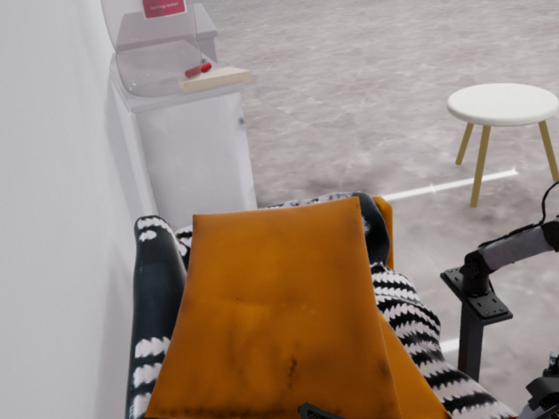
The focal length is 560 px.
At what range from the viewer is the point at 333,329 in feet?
2.973

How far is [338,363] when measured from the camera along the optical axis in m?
0.871

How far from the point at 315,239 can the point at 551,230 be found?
469 mm

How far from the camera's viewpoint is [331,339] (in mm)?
895

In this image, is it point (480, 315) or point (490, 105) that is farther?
point (490, 105)

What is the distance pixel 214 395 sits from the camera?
84.6 centimetres

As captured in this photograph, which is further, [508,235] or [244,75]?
[244,75]

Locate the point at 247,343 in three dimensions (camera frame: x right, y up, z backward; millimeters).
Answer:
(-52, -215, -892)

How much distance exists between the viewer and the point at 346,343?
0.893m

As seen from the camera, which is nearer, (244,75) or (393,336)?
(393,336)

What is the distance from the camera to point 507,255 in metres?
1.237

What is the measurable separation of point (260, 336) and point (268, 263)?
158 millimetres

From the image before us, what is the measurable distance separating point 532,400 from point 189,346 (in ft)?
1.677

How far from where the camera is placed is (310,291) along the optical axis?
0.956 meters

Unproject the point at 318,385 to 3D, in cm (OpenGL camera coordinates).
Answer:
(6.0, -27.1, -85.2)

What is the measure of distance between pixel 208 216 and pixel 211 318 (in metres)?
0.343

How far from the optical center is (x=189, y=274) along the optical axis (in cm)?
107.7
